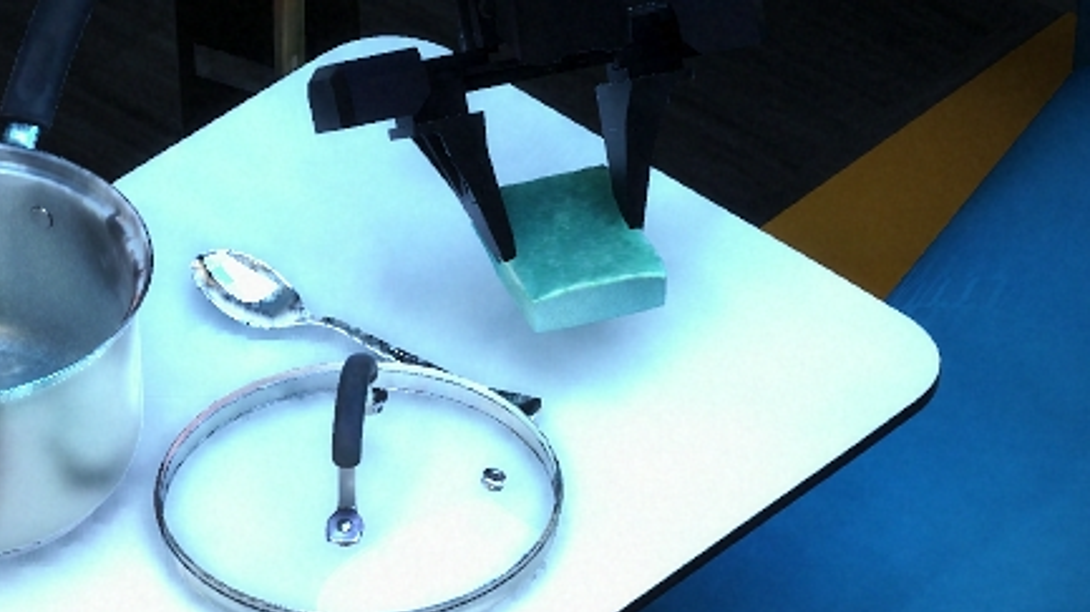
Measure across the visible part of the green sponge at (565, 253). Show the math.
True size ~ 5.9 cm
Opposite edges: (503, 286), (626, 222)
Apparent size = sqrt((626 - 503)**2 + (286 - 222)**2) = 139 px
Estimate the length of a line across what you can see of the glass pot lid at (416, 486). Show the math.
True size ~ 16.7 cm
Opposite edges: (166, 549), (553, 453)
Apparent size = sqrt((553 - 166)**2 + (549 - 453)**2) = 399 px
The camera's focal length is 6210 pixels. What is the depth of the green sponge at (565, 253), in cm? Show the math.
Distance from the camera = focal length * true size / apparent size = 6210 * 5.9 / 139 = 263.6 cm
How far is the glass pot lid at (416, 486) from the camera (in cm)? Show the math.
Distance from the camera = focal length * true size / apparent size = 6210 * 16.7 / 399 = 259.9 cm
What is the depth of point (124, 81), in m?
3.845
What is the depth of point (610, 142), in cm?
261.3
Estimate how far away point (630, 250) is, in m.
2.584
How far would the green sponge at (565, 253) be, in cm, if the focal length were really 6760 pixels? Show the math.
Distance from the camera = focal length * true size / apparent size = 6760 * 5.9 / 139 = 286.9 cm
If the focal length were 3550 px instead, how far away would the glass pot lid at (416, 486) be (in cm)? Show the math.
Distance from the camera = focal length * true size / apparent size = 3550 * 16.7 / 399 = 148.6 cm
